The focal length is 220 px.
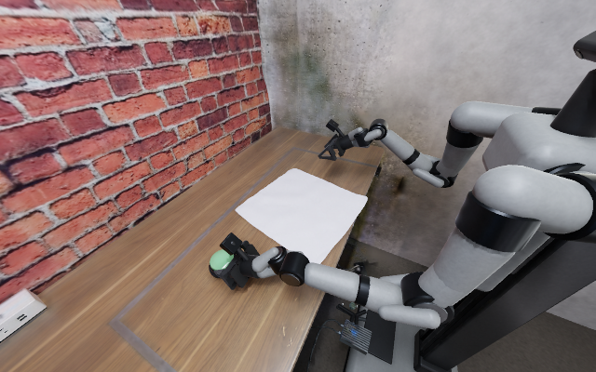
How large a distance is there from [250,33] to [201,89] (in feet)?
1.42

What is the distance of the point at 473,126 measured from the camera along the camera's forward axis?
21.62 inches

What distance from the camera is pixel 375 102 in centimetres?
115.8

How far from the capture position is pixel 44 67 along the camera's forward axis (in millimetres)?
535

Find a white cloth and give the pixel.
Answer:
[312,216]

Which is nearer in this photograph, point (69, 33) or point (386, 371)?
point (69, 33)

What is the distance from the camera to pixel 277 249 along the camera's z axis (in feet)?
1.81

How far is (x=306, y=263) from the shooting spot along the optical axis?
1.705 ft

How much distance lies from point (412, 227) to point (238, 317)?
4.300 ft

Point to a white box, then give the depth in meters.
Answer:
(23, 313), 0.556 meters

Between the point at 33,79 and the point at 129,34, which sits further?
the point at 129,34

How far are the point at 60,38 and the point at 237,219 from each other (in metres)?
0.69

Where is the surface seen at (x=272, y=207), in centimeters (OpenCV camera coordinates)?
(-10.5, 9.0, 88.9)

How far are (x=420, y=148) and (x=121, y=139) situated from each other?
133.0 centimetres

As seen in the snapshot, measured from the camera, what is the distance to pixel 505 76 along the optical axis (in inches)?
34.48

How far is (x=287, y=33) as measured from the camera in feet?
3.85

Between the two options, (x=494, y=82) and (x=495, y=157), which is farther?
(x=494, y=82)

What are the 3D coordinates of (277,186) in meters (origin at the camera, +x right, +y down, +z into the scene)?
(-0.092, 0.002, 0.998)

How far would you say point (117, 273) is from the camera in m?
0.67
